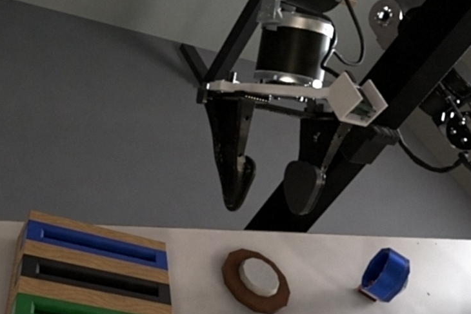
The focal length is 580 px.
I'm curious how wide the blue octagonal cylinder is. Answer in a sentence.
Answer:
A gripper closing on the blue octagonal cylinder needs an opening of about 2.3 inches.
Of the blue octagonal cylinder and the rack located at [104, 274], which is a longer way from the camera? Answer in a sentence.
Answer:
Between the blue octagonal cylinder and the rack located at [104, 274], the one lying at greater depth is the blue octagonal cylinder.
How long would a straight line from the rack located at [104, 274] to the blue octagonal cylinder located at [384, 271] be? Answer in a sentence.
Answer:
The real-world distance between the rack located at [104, 274] and the blue octagonal cylinder located at [384, 271] is approximately 14.0 inches.
